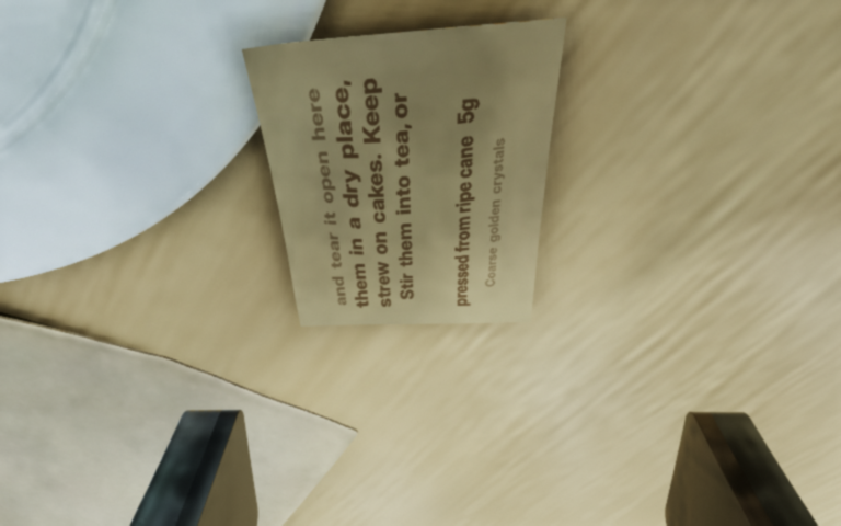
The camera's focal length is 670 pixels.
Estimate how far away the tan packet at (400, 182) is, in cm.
11.1
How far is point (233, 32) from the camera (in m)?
0.096
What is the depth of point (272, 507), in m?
0.177
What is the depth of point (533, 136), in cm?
10.7
